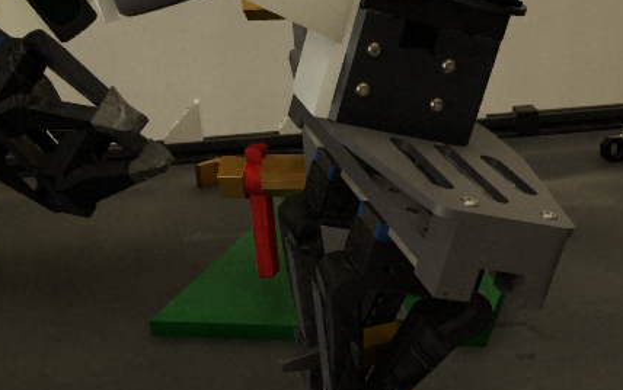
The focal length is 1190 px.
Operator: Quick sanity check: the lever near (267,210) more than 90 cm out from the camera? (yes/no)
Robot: No
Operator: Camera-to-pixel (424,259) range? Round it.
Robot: 31 cm
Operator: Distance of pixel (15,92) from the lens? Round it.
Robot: 61 cm
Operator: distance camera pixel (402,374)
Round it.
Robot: 38 cm
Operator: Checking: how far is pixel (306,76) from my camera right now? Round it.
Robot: 36 cm
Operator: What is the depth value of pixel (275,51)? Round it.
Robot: 206 cm
